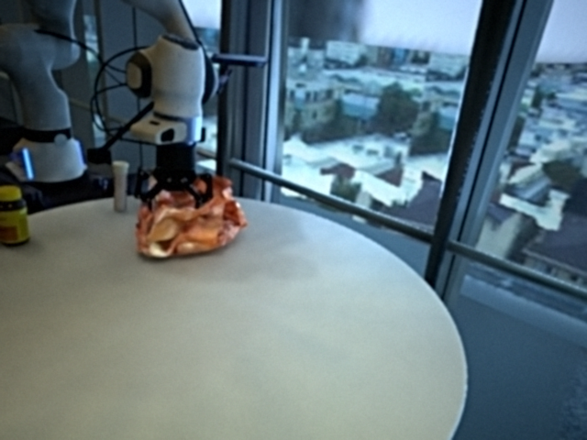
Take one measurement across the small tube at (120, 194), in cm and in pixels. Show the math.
Real span: about 9.4 cm
Edges: (120, 173), (120, 212)
Apparent span = 212 - 173 = 39 px
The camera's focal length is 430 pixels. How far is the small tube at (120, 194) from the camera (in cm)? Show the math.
Depth = focal length * real span / apparent span = 430 * 9.4 / 39 = 103.6 cm
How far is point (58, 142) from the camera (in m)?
1.138
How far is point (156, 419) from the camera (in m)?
0.499
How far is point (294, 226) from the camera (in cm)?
104.7
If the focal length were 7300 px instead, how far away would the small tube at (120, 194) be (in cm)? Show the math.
Depth = focal length * real span / apparent span = 7300 * 9.4 / 39 = 1759.5 cm
